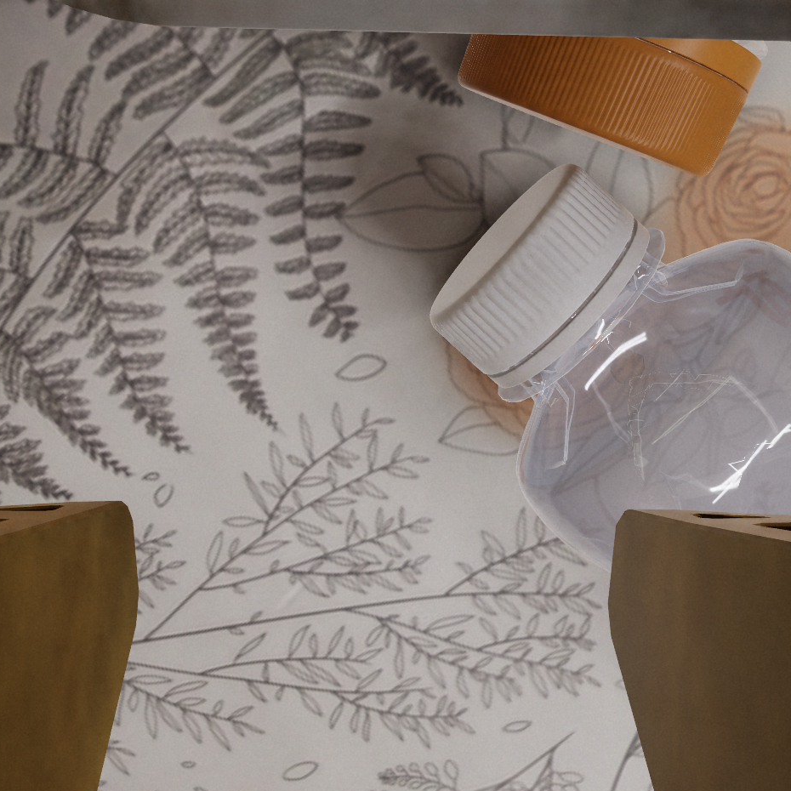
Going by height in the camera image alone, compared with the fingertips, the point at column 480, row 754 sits lower.
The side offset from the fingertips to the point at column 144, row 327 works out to 4 centimetres to the left.
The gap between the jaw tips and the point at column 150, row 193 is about 10 centimetres.
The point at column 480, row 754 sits 12 centimetres from the gripper's fingertips.
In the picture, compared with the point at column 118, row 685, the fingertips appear higher.
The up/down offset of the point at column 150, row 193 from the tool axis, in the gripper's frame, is 3 centimetres up.
